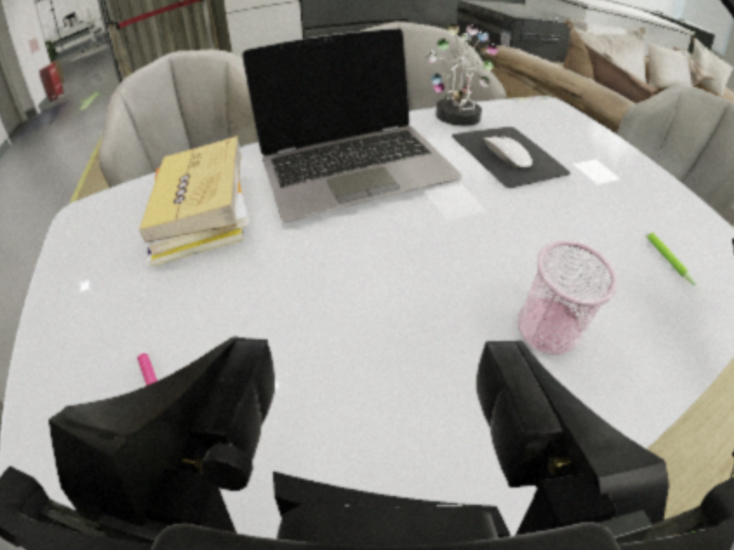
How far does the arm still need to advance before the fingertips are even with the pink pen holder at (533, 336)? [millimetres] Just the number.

241

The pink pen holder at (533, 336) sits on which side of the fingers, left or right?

right

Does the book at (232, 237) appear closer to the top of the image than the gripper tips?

yes

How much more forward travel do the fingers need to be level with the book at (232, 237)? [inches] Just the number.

15.6

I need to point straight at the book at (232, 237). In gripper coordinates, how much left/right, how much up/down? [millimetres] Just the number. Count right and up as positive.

[-201, -57]

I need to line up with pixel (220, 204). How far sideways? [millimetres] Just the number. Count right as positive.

-206

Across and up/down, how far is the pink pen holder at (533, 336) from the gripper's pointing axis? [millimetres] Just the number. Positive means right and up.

[168, -128]

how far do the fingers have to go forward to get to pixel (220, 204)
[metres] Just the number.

0.377

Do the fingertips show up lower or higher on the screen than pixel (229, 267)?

lower

